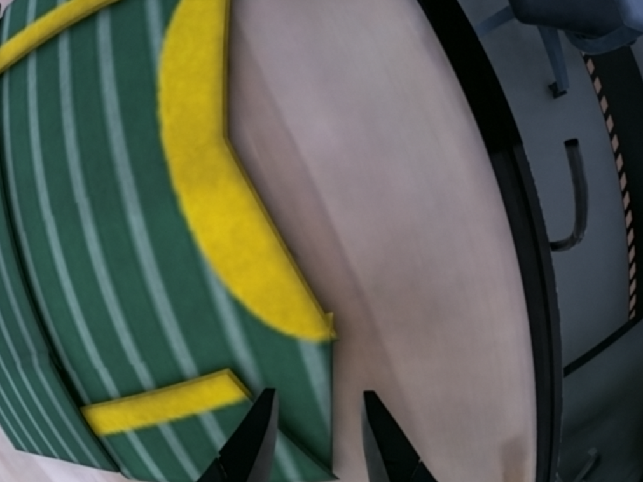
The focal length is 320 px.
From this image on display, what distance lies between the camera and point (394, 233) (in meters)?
0.113

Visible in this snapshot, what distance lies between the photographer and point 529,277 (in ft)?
0.378

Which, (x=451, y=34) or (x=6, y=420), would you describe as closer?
(x=451, y=34)

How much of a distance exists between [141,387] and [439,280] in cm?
13.9

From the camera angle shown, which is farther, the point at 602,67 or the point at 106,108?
the point at 602,67

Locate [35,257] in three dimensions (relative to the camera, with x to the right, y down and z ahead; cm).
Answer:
(-14.1, 0.8, 11.3)

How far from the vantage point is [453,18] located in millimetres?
102

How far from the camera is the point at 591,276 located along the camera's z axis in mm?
999

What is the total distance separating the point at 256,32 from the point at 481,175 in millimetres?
102

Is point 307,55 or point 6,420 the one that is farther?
point 6,420

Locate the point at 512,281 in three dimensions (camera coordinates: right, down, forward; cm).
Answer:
(7.9, 1.7, 11.5)

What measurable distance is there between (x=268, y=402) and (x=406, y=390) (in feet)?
0.203

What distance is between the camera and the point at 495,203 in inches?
4.36

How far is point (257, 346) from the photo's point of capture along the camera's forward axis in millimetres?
116

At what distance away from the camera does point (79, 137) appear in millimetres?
105

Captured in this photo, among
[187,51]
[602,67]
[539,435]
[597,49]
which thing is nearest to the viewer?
[187,51]

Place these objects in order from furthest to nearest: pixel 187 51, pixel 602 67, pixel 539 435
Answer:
1. pixel 602 67
2. pixel 539 435
3. pixel 187 51

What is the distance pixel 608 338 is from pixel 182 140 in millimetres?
1735

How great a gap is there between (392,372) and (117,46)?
0.180 m

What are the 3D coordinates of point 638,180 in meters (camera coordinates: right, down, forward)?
(1.434, -0.276, 0.920)

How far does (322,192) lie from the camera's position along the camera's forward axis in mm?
112

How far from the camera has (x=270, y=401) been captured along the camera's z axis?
9.4 cm

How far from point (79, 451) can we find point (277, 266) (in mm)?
178
